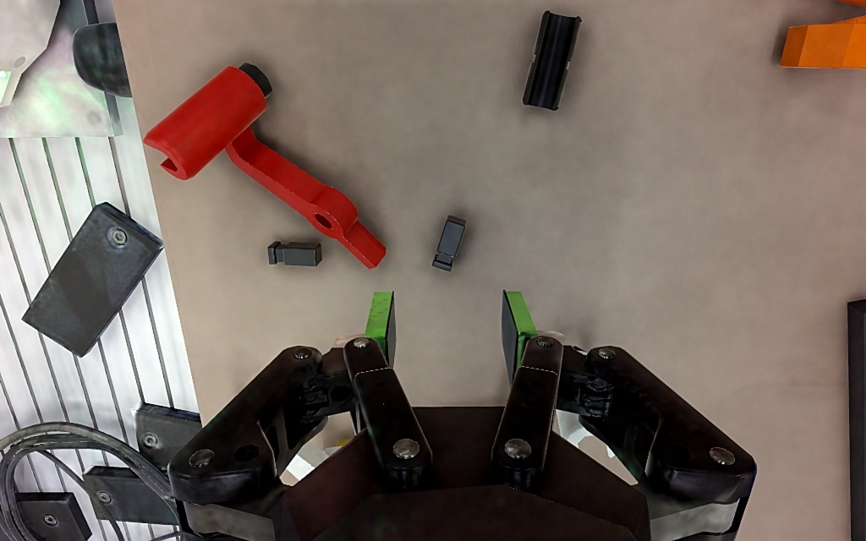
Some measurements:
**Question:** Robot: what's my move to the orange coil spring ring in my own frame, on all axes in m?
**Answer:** right 0.149, up 0.106, forward 0.034

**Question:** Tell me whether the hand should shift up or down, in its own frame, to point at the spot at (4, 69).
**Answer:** up

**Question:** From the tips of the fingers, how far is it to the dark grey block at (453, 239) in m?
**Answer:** 0.067

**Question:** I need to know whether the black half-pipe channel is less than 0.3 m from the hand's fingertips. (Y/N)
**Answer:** Y

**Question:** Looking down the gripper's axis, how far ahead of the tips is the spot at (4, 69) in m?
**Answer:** 0.214

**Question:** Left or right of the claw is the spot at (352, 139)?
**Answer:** left

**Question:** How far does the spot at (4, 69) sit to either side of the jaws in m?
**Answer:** left 0.318

